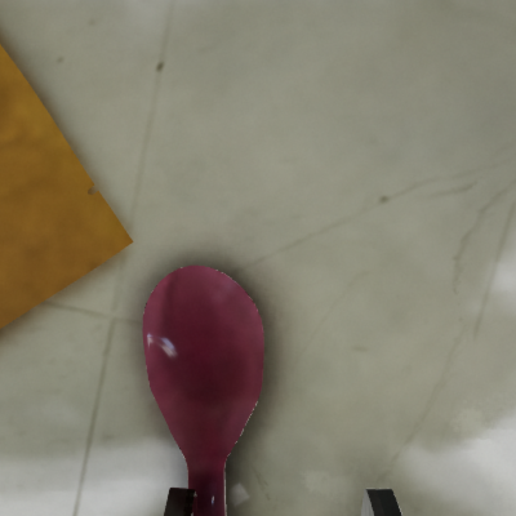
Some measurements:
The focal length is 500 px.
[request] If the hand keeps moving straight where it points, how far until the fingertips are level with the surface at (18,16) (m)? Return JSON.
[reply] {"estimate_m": 0.059}
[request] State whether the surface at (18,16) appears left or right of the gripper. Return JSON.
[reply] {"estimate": "left"}
